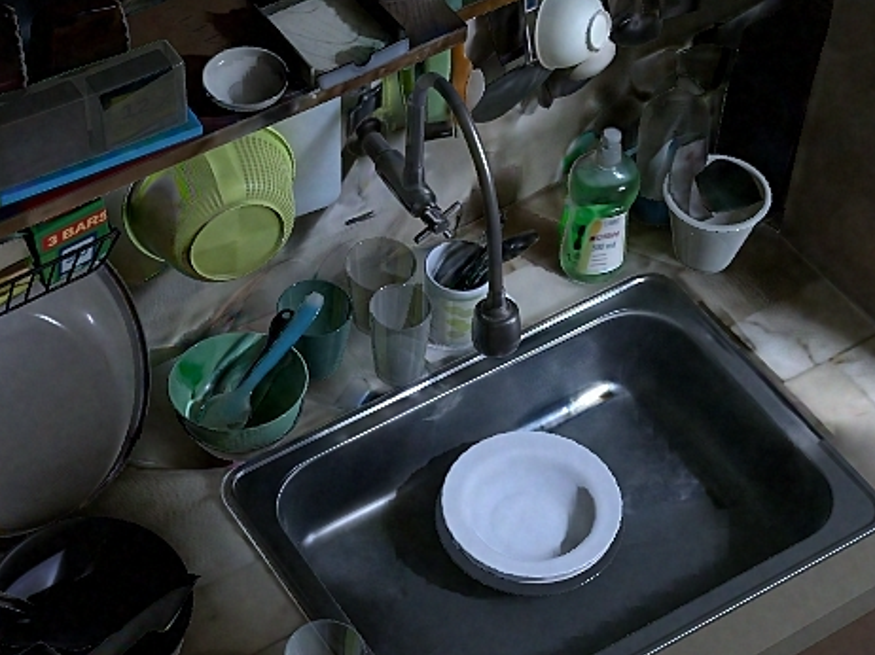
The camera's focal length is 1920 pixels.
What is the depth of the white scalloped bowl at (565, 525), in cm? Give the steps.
True span ≈ 20.4 cm
Opposite edges: (441, 504), (620, 504)
Apparent span = 620 - 441 = 179 px
Depth = focal length × true span / apparent span = 1920 × 20.4 / 179 = 218.8 cm
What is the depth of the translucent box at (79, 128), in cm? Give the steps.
True span ≈ 9.0 cm
Opposite edges: (61, 73), (95, 173)
Apparent span = √((95 - 61)² + (173 - 73)²) = 106 px
Depth = focal length × true span / apparent span = 1920 × 9.0 / 106 = 163.0 cm
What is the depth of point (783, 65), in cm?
222.3
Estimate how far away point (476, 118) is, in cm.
216.5
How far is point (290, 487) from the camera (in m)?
2.159
